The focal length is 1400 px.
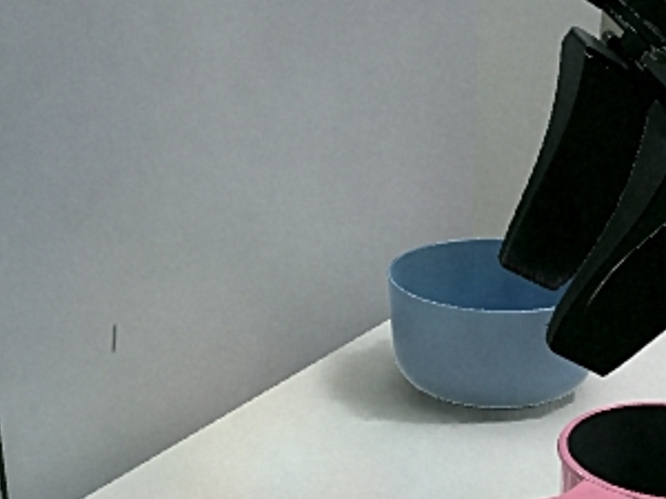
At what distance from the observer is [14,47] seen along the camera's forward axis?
549mm

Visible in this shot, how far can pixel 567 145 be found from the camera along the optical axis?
15.87 inches

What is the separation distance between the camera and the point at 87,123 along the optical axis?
58.9 centimetres

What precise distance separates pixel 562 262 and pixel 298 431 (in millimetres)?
274

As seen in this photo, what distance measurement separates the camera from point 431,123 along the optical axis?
83.0 centimetres

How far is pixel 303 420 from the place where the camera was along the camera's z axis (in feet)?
2.22

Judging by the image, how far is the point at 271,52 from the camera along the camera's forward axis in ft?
2.25

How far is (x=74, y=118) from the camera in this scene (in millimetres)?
582

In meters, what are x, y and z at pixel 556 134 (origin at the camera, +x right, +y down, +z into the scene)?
(0.065, -0.034, 0.407)

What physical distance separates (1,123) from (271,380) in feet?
0.78

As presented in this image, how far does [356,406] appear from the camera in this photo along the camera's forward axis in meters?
0.69

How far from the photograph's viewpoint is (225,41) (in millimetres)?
656

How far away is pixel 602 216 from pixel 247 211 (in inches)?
11.89

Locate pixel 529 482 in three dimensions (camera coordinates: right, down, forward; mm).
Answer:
(87, 104, 614)

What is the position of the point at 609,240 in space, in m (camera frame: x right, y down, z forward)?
(0.072, -0.002, 0.363)
